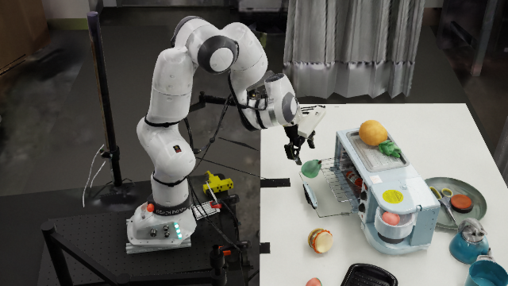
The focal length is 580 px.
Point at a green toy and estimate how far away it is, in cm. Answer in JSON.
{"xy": [311, 171], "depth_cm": 207.9}
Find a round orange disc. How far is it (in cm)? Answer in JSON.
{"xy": [457, 205], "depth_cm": 202.3}
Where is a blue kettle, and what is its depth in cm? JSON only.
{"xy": [471, 250], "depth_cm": 181.5}
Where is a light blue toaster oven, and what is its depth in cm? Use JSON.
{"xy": [413, 209], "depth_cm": 175.2}
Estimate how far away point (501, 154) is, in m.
2.834
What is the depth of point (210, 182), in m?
2.125
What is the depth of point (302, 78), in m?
3.822
